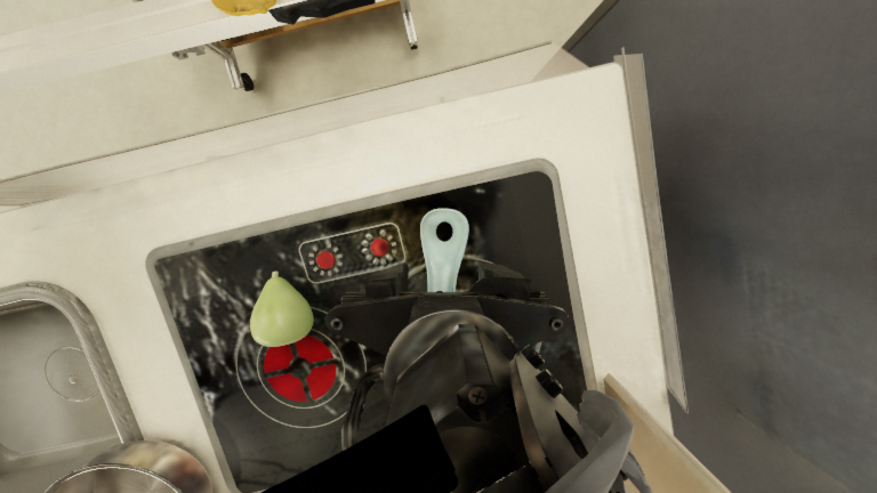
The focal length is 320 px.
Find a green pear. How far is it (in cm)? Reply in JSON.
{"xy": [275, 328], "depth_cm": 18.1}
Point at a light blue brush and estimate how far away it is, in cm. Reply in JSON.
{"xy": [447, 261], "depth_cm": 20.6}
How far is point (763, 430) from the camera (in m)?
0.332
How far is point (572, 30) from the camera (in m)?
0.817
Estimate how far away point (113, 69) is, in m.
0.841
